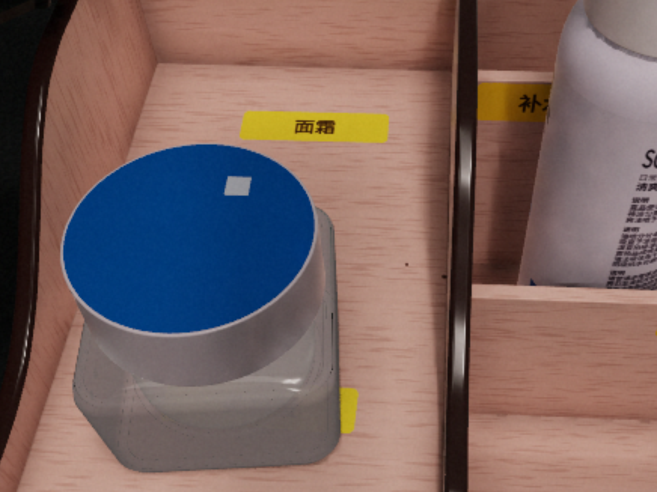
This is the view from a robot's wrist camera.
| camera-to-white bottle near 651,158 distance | 0.193 meters |
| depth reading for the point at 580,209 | 0.213 meters |
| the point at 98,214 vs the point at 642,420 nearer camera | the point at 98,214 |
